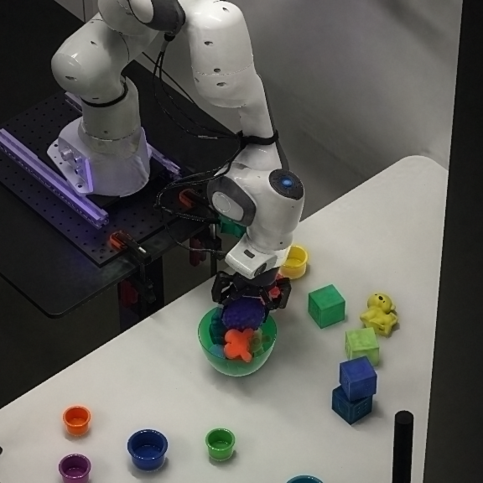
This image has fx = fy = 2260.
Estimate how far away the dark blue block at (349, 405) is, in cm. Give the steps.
Real size: about 7.5 cm
Edges: (332, 400), (369, 412)
Size in pixels = sqrt((369 - 332)^2 + (412 - 400)^2) = 39 px
Distance from the camera = focal length * real size / size in pixels = 2260 * 7.5 / 39 = 434.6 cm
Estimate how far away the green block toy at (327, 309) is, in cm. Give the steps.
Real size: about 7.5 cm
Edges: (319, 288), (333, 324)
Size in pixels = sqrt((333 - 319)^2 + (324 - 288)^2) = 39 px
Distance from the camera = focal length * real size / size in pixels = 2260 * 7.5 / 39 = 434.6 cm
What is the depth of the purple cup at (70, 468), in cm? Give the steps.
Real size: about 5.8 cm
Edges: (58, 468), (90, 468)
Size in pixels = 90 - 58 = 32 px
Distance from the camera = focal length * real size / size in pixels = 2260 * 5.8 / 32 = 409.6 cm
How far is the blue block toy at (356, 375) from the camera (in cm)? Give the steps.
Real size: about 7.3 cm
Edges: (352, 359), (363, 397)
Size in pixels = sqrt((363 - 352)^2 + (397 - 359)^2) = 40 px
Distance from the camera = focal length * real size / size in pixels = 2260 * 7.3 / 40 = 412.4 cm
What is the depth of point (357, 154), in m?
4.976
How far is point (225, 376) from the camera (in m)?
4.327
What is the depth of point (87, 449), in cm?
420.6
